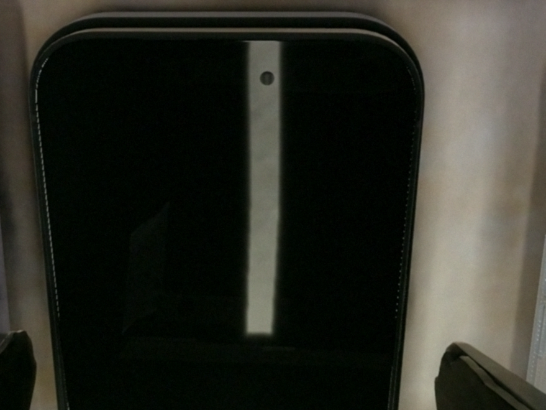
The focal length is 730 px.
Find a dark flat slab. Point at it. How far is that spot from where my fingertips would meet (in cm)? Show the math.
Where the fingertips would meet: at (230, 327), depth ~ 14.1 cm
Dark flat slab: at (293, 257), depth ~ 14.1 cm
Forward = object depth - fingertip depth = 14.1 - 14.1 = 0.0 cm
Right of the fingertips ~ 1.2 cm
Down from the fingertips ~ -1.3 cm
Straight-line distance = sqrt(forward**2 + right**2 + down**2) = sqrt(0.0**2 + 1.2**2 + (-1.3)**2) = 1.8 cm
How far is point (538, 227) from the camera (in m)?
0.16
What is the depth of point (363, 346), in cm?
14.7
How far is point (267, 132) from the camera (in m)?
0.13
